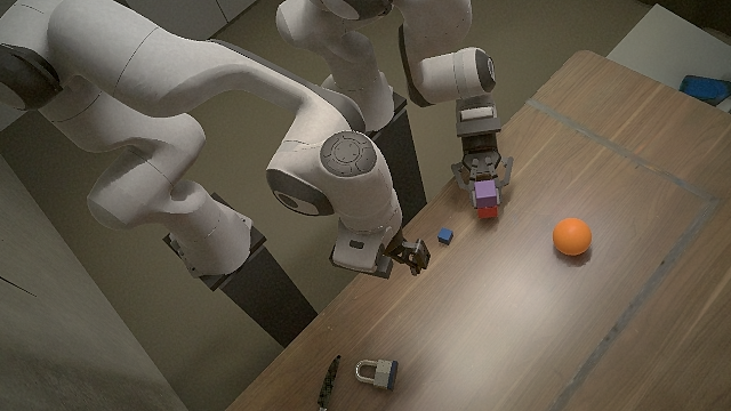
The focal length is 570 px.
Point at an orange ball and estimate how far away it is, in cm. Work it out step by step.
Position in the image: (567, 235)
Endpoints: (572, 218), (572, 254)
Apparent size = 254 − 218 = 36 px
Real size ≈ 7.2 cm
Depth = focal length × real size / apparent size = 570 × 7.2 / 36 = 114.0 cm
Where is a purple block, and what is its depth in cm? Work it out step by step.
Position in the image: (484, 190)
Endpoints: (484, 180), (487, 207)
Apparent size = √((487 − 484)² + (207 − 180)²) = 27 px
Real size ≈ 5.7 cm
Depth = focal length × real size / apparent size = 570 × 5.7 / 27 = 120.3 cm
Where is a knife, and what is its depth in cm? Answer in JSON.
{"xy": [327, 389], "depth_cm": 112.5}
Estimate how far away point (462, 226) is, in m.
1.254
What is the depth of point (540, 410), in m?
1.030
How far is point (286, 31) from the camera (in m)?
1.151
